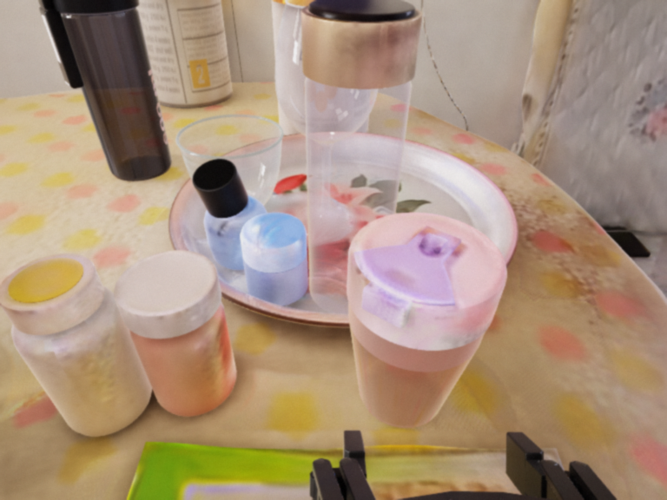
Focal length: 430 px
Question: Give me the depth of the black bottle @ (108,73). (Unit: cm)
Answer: That's 41.4 centimetres.

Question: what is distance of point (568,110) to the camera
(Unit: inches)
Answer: It's roughly 30.1 inches from the lens.

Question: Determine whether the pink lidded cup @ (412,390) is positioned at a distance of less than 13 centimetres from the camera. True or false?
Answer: False.

